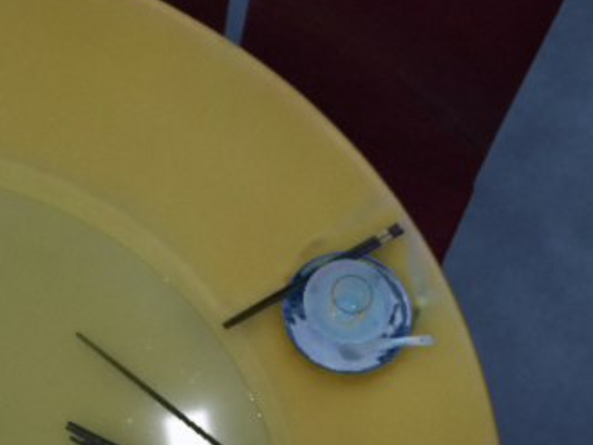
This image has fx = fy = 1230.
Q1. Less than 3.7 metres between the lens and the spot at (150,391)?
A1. Yes.

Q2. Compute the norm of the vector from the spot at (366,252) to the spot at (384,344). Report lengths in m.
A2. 0.12

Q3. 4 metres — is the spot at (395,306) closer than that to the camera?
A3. Yes.

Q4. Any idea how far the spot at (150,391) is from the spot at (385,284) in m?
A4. 0.32

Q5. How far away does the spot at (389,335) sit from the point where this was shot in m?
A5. 1.55

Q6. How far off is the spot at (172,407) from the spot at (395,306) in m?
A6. 0.31

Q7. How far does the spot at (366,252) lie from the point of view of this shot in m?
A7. 1.57

